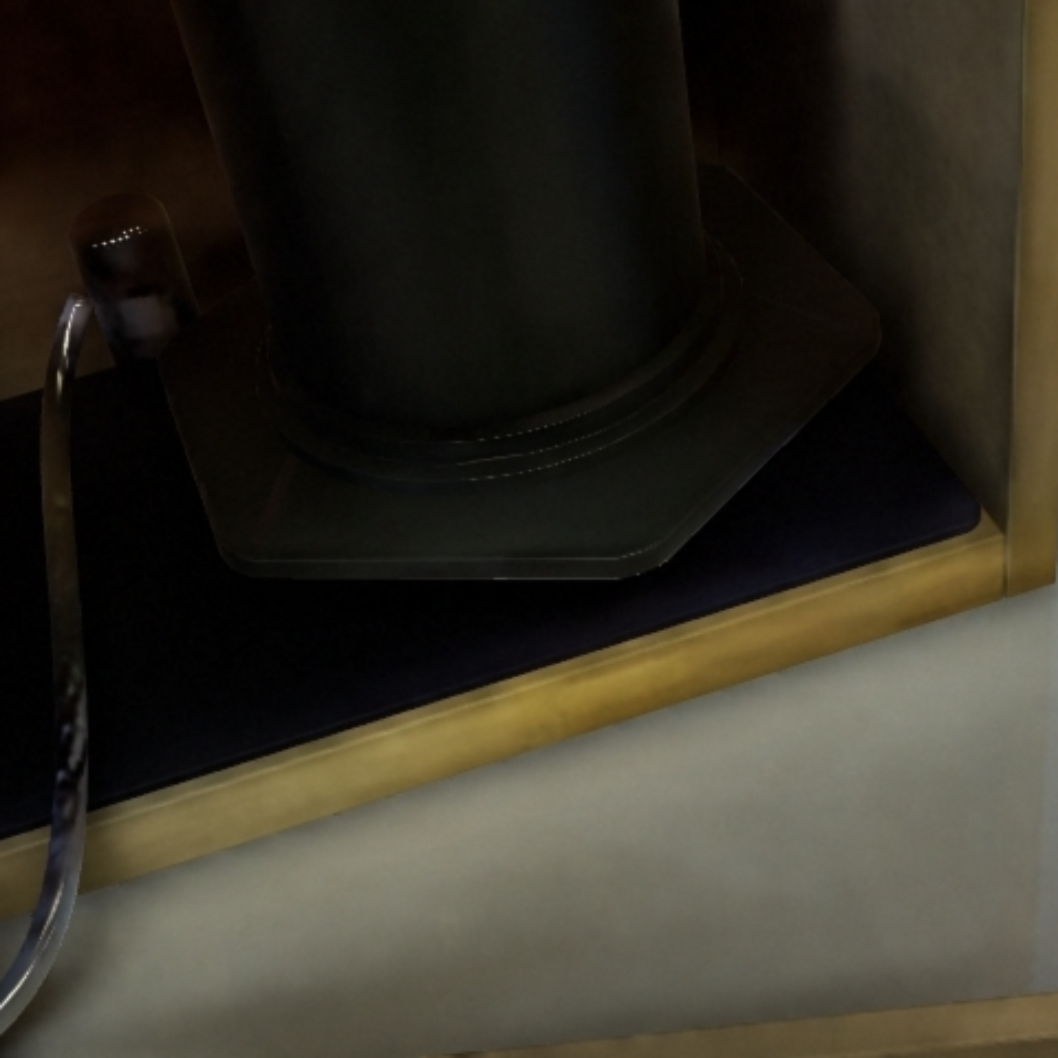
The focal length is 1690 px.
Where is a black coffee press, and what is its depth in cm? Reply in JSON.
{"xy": [510, 384], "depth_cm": 21.9}
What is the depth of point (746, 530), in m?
0.243
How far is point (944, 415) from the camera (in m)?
0.245
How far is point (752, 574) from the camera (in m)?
0.236
